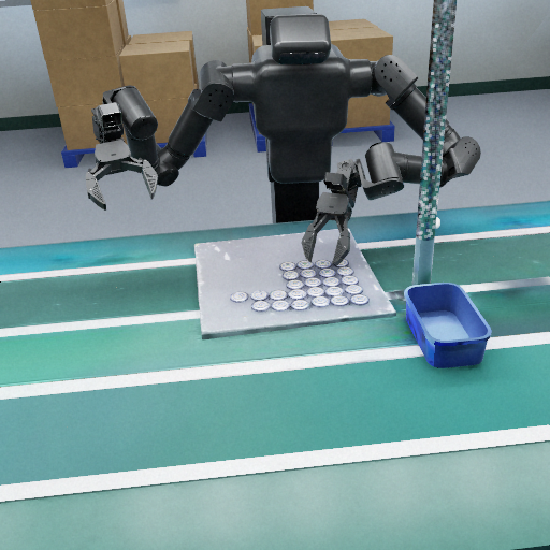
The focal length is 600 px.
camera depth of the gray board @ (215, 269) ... 165 cm.
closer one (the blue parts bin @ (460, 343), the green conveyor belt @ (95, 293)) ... The blue parts bin.
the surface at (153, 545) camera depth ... 94 cm.
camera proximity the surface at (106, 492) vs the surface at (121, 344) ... The surface at (106, 492).
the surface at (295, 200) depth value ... 201 cm.
